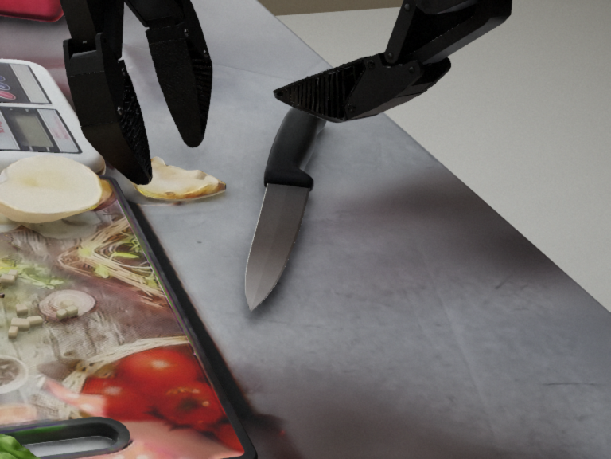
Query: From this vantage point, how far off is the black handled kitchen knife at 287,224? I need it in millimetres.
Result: 962 millimeters
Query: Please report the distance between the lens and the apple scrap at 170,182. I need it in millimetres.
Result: 1016 millimeters
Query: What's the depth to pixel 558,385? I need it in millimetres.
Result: 840 millimeters
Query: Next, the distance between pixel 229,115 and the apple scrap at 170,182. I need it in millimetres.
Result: 127 millimeters
